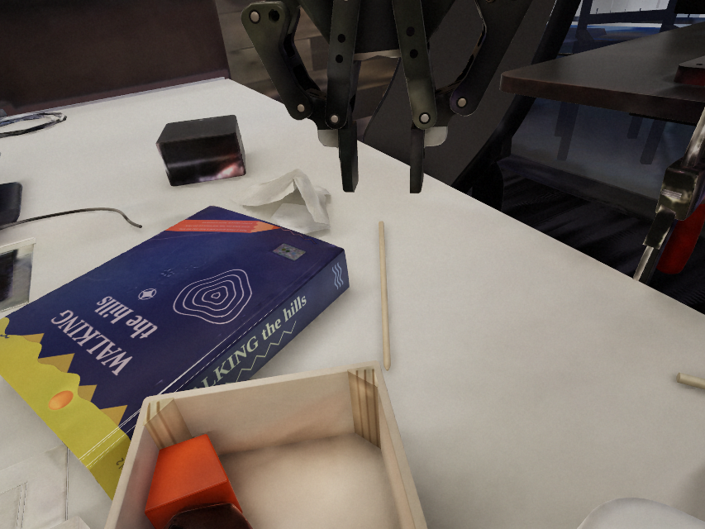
(1) Distance from camera: which is greater, the black box at (x=220, y=149) or the crumpled tissue at (x=285, y=214)? Answer in a sentence.
Solution: That would be the black box.
(2) what is distance of the chopstick at (x=386, y=355) to the camera
Tell me briefly.
Solution: Roughly 31.2 cm from the viewpoint.
(3) From the camera's point of view, is the surface at (x=228, y=163) more than 30 cm away?
Solution: Yes
(4) Which has the larger distance to the camera, the surface at (x=192, y=33) or the surface at (x=354, y=418)? Answer in a sentence.
Solution: That's the surface at (x=192, y=33).
(5) At what distance from the camera does the surface at (x=126, y=70) appear? Tell me briefly.
Solution: Roughly 122.6 cm.
